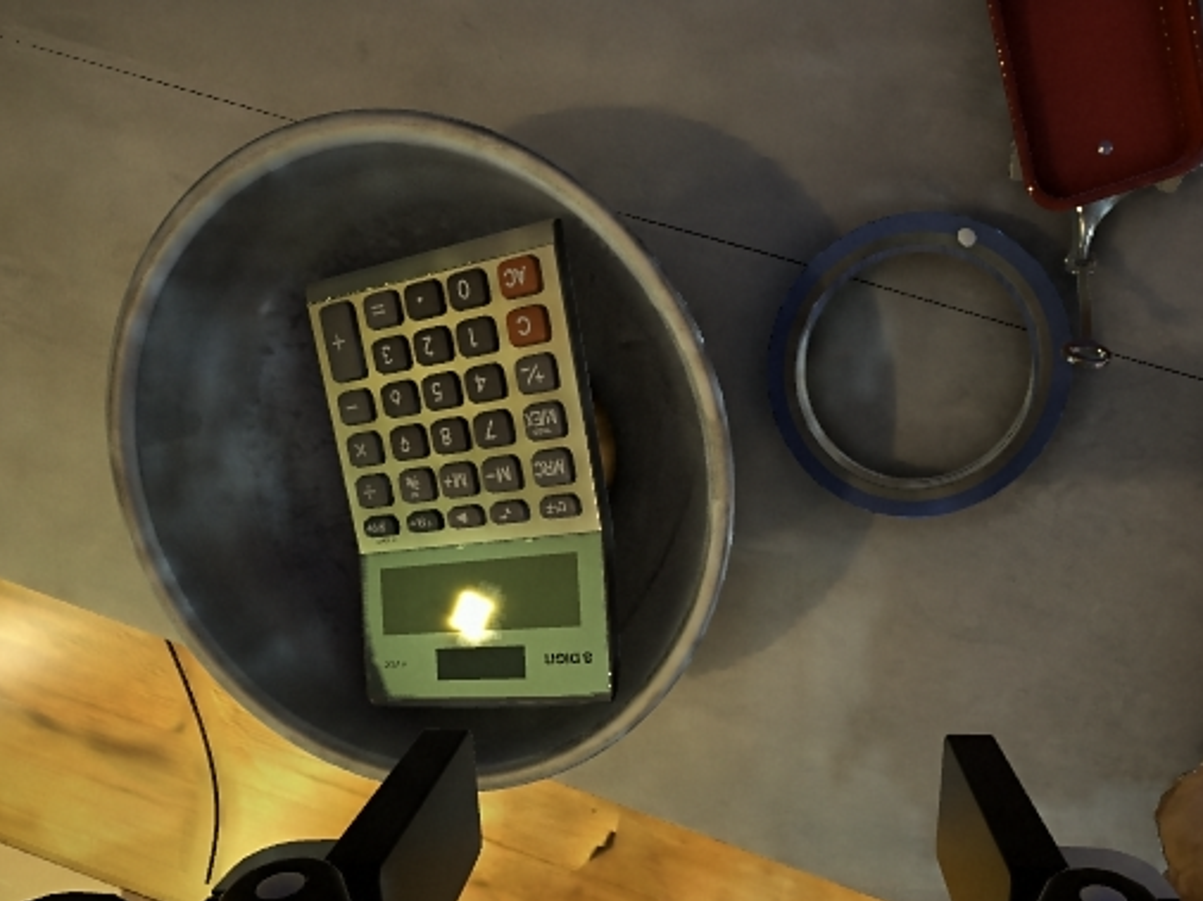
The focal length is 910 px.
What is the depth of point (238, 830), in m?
1.42
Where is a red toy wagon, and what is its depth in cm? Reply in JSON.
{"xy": [1082, 129], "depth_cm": 26.0}
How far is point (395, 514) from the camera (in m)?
0.30
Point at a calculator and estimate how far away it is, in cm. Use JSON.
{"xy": [533, 566], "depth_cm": 28.3}
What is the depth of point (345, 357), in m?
0.29
